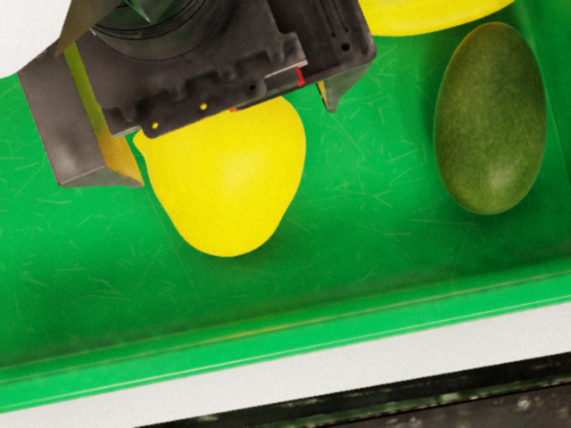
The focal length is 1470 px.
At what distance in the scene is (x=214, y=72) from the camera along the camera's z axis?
56.2cm

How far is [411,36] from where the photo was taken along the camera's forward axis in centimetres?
77.6

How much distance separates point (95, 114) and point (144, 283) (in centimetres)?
16.7

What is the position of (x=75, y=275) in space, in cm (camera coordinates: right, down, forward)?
(-10.6, 3.1, 74.4)

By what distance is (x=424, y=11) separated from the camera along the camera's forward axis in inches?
28.94

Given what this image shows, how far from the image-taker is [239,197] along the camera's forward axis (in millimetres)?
692

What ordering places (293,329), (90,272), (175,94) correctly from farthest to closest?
(90,272) → (293,329) → (175,94)

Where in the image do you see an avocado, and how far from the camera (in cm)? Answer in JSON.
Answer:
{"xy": [469, 138], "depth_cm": 71.4}

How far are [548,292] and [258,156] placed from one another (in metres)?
0.15

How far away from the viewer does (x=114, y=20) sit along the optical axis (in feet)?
1.60

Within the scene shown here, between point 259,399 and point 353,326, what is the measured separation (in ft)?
0.28

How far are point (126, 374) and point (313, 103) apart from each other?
18.3cm

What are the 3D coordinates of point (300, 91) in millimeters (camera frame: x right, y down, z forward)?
(8, -64, 768)

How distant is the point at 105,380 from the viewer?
672 mm

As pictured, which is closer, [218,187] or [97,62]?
[97,62]

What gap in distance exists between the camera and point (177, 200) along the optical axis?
0.70 m

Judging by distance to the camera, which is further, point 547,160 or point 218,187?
point 547,160

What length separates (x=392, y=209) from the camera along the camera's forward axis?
75.7cm
